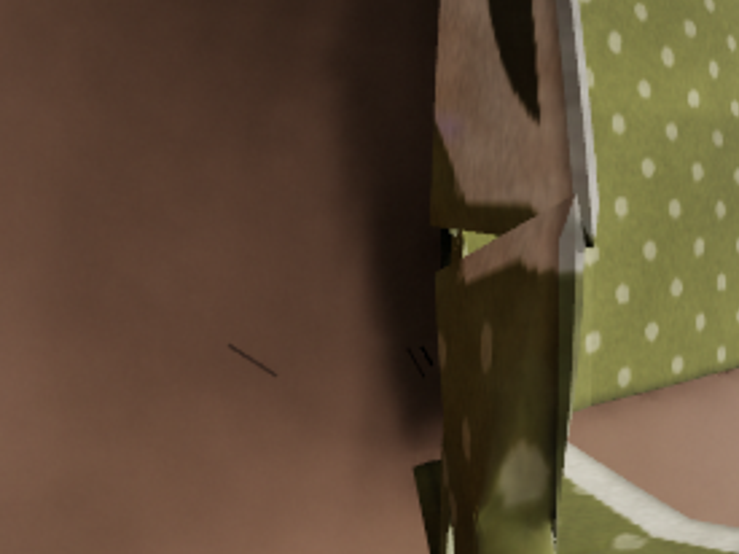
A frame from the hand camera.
how far away is the green polka-dot cloth seen at (654, 135) from the camera in this shot
1. 14.0cm
2. 29.2cm
=> 2. 29.2cm
distance the green polka-dot cloth seen at (654, 135) and the surface at (557, 305)
1. 23.2cm
2. 11.4cm
3. 2.8cm
4. 5.6cm
=> 1. 23.2cm
Which sits in front relative to the camera, the surface at (409, 396) or the surface at (557, 305)?
1. the surface at (409, 396)
2. the surface at (557, 305)
=> 2. the surface at (557, 305)
what is distance between the surface at (98, 95) and the surface at (409, 396)
1. 31.2cm
2. 14.2cm
=> 2. 14.2cm
